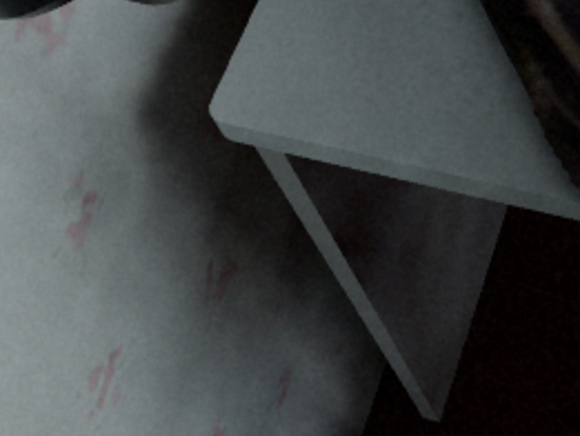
[request] How far does the camera sit from pixel column 436, row 256? (in millimeters)
[reply] 1153 mm
[request] Along the viewing direction, how far away is pixel column 305, row 78? (in millimeters)
[reply] 681 mm
[request] From this vantage point, how far off is pixel column 236, row 125? (in millimeters)
[reply] 681 mm
[request] What's the as-the-crow-flies distance from pixel column 430, row 207 to pixel column 434, row 408? (in millimeters)
[reply] 308 mm
[request] Tell me whether pixel column 312, row 43 is closer to the camera than pixel column 430, row 207. Return a boolean.
[reply] true
